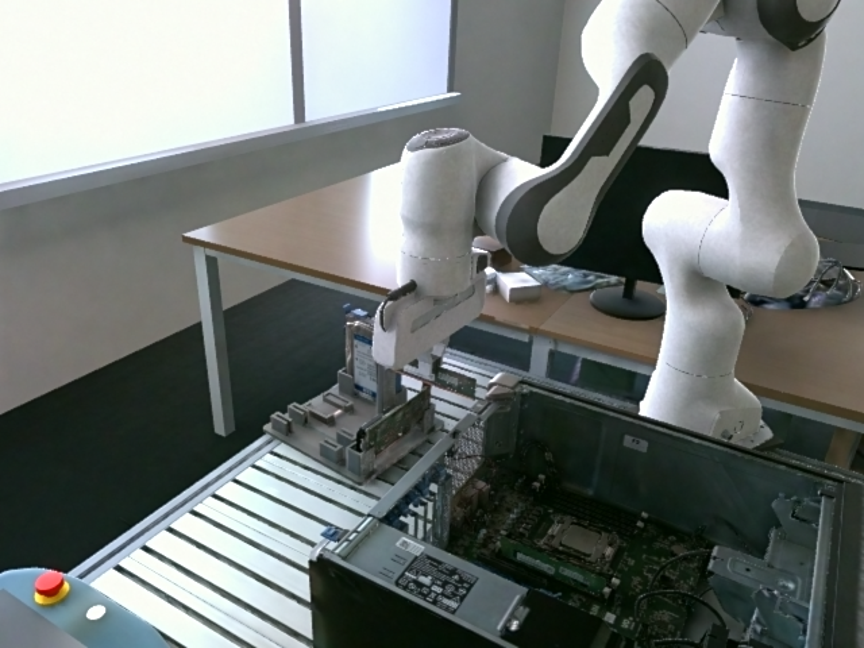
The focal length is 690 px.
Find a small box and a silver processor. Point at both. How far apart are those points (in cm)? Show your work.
Small box: pixel (512, 290), depth ≈ 180.2 cm
Silver processor: pixel (577, 533), depth ≈ 89.8 cm
Offset in the image plane ≈ 35.8 cm
Depth offset = 180.2 - 89.8 = 90.4 cm
Total distance = sqrt(offset in the image plane^2 + depth offset^2) = sqrt(35.8^2 + 90.4^2) = 97.2 cm
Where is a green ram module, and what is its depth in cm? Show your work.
Pixel: (566, 571)
Edge pixels: (499, 543), (603, 588)
Size in the image = sqrt((603 - 499)^2 + (588 - 543)^2) = 113 px
Real size ≈ 13.2 cm
Depth = focal length * real size / size in the image = 690 * 13.2 / 113 = 80.6 cm
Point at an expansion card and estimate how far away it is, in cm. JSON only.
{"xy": [389, 424], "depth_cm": 104.4}
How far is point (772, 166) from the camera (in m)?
0.894
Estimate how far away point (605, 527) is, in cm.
91.4
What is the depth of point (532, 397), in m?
0.959
